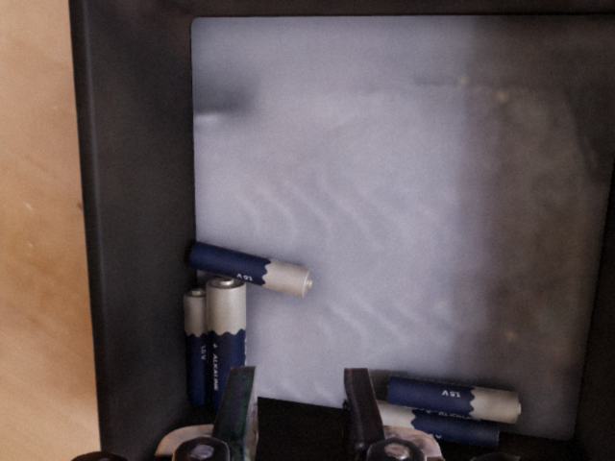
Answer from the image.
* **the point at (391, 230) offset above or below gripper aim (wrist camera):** up: 4 cm
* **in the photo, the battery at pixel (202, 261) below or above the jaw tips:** above
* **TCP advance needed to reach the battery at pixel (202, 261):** 5 cm
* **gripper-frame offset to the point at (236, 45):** left: 2 cm, then up: 10 cm, then forward: 6 cm
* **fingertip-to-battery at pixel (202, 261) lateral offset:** left: 4 cm
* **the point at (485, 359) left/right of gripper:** right
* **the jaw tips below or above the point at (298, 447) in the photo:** above
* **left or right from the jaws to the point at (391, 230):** right
